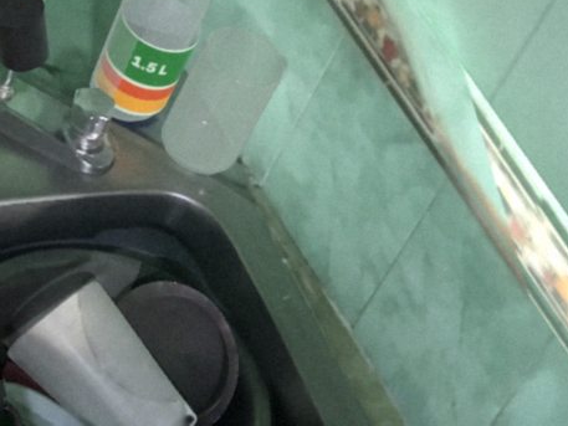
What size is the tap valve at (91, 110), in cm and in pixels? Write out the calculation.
Actual size ~ 6.1 cm
Edge pixels: (83, 146), (97, 88)
Apparent size = sqrt((97 - 83)**2 + (146 - 88)**2) = 60 px
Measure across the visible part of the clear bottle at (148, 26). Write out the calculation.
Actual size ~ 9.4 cm
Edge pixels: (116, 14), (196, 45)
Apparent size = sqrt((196 - 116)**2 + (45 - 14)**2) = 86 px
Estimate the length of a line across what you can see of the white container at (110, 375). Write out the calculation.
Actual size ~ 10.0 cm
Edge pixels: (66, 408), (147, 349)
Apparent size = sqrt((147 - 66)**2 + (408 - 349)**2) = 100 px
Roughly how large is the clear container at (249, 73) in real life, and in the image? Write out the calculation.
Actual size ~ 16.1 cm
Edge pixels: (188, 170), (256, 33)
Apparent size = sqrt((256 - 188)**2 + (170 - 33)**2) = 153 px
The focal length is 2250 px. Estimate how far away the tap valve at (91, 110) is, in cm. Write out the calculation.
Distance from the camera = focal length * actual size / apparent size = 2250 * 6.1 / 60 = 228.8 cm
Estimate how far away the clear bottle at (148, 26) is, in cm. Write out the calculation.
Distance from the camera = focal length * actual size / apparent size = 2250 * 9.4 / 86 = 245.9 cm
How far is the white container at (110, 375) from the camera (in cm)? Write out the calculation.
Distance from the camera = focal length * actual size / apparent size = 2250 * 10.0 / 100 = 225.0 cm
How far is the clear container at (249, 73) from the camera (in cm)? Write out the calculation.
Distance from the camera = focal length * actual size / apparent size = 2250 * 16.1 / 153 = 236.8 cm
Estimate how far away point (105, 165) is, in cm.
231.9
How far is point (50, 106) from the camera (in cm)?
232.2
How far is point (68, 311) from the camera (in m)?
2.224
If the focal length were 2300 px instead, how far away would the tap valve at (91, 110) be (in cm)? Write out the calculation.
Distance from the camera = focal length * actual size / apparent size = 2300 * 6.1 / 60 = 233.8 cm
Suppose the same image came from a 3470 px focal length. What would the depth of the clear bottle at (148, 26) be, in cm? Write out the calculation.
Distance from the camera = focal length * actual size / apparent size = 3470 * 9.4 / 86 = 379.3 cm
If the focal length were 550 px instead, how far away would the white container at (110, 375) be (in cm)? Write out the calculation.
Distance from the camera = focal length * actual size / apparent size = 550 * 10.0 / 100 = 55.0 cm
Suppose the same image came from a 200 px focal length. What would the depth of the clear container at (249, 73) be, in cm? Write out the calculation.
Distance from the camera = focal length * actual size / apparent size = 200 * 16.1 / 153 = 21.0 cm
